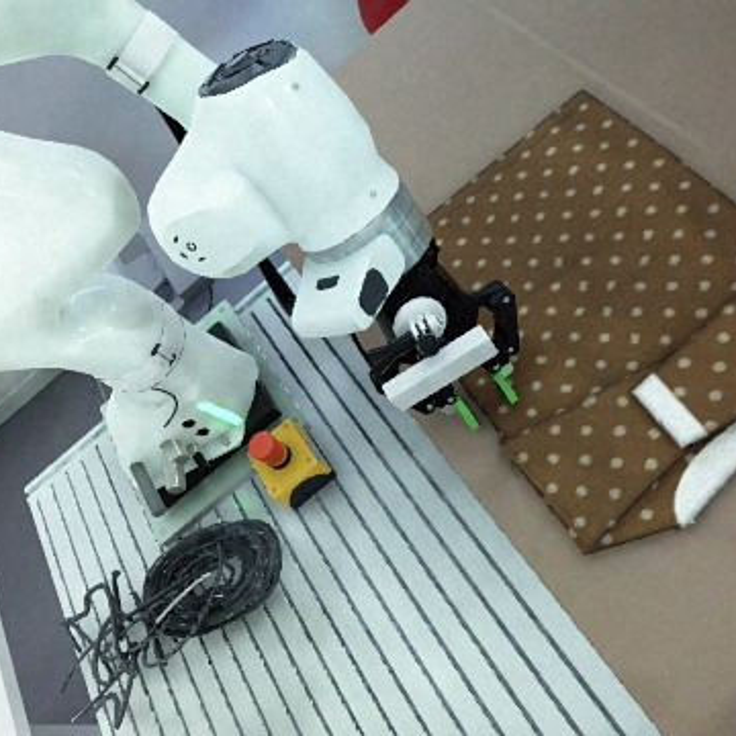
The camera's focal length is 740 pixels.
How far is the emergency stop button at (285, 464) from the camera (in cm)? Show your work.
Actual size ≈ 7.6 cm
Edges: (261, 481), (316, 444)
Apparent size = √((316 − 261)² + (481 − 444)²) = 66 px
Depth = focal length × actual size ÷ apparent size = 740 × 7.6 ÷ 66 = 85.2 cm
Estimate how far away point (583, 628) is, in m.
0.570
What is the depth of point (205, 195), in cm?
50.6
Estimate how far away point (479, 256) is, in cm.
73.9
